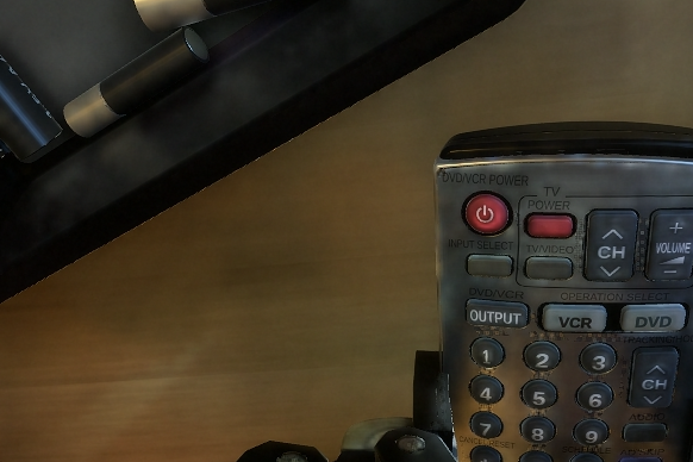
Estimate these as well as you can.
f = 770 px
Question: Is the gripper's aim off the small battery @ 164,66 by no more than 2 in? Write 1 for yes and 0 for no.
Answer: 0

Question: 2 in forward along the gripper axis — would that still leave it short of the small battery @ 164,66? Write 1 for yes and 0 for no.
Answer: 0

